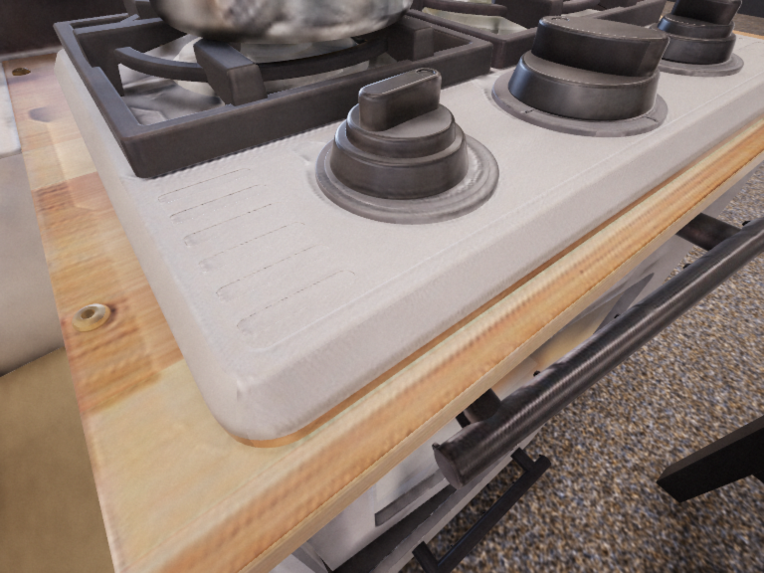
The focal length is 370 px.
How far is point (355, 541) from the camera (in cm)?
28.8
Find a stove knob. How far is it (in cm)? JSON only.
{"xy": [559, 64], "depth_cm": 12.2}
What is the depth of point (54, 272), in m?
0.090
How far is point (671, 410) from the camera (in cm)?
61.9
